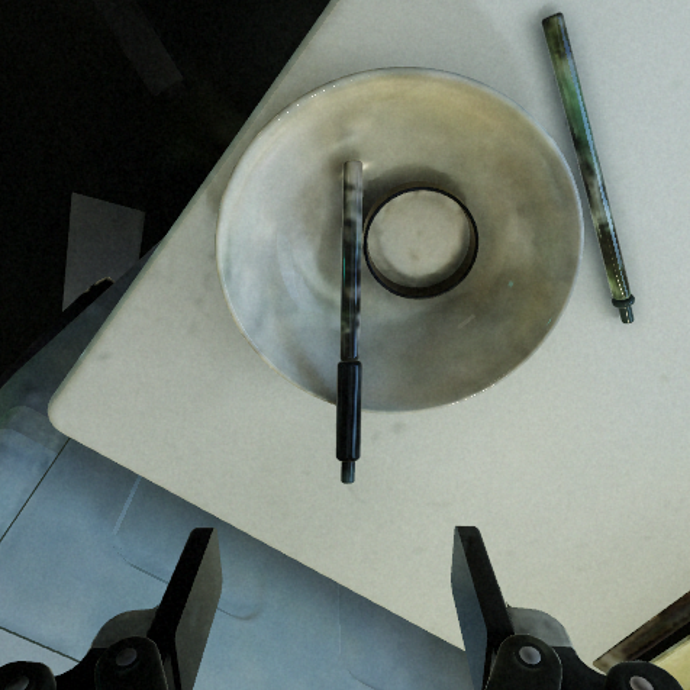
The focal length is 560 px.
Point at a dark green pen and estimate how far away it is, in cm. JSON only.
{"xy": [560, 54], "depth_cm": 22.1}
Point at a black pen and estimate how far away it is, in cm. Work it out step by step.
Position in the image: (350, 208)
Endpoints: (348, 483), (350, 159)
Apparent span = √((350 − 348)² + (483 − 159)²) = 324 px
Actual span ≈ 13.4 cm
Depth = focal length × actual span / apparent span = 560 × 13.4 / 324 = 23.2 cm
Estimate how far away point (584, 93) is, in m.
0.235
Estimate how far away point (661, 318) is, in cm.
28.2
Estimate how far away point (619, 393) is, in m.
0.301
